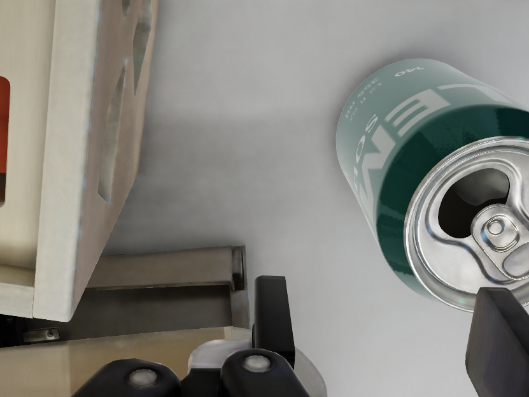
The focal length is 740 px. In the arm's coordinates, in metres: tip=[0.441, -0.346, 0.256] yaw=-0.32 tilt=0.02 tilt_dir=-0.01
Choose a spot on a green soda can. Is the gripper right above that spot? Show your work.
Green soda can: at (508, 170)
Where the gripper would land: (311, 144)
Gap right in the picture ≈ 0.044 m
Gap up in the picture ≈ 0.023 m, after correcting for the viewing angle (in raw pixels, the point is below the landing spot)
Picture right, in the arm's axes = (cos(yaw), sin(yaw)) = (cos(-0.32), sin(-0.32)) = (0.949, -0.315)
Picture up, in the arm's axes = (-sin(yaw), cos(yaw)) = (0.315, 0.949)
Move = gap right × picture right + gap up × picture up = 0.044 × (0.949, -0.315) + 0.023 × (0.315, 0.949) = (0.049, 0.008) m
New position = tip + move = (0.441, -0.346) + (0.049, 0.008) = (0.490, -0.338) m
Length of the move = √(0.049² + 0.008²) = 0.050 m
Lined up (within 0.02 m)? 0.050 ≥ 0.02, so no
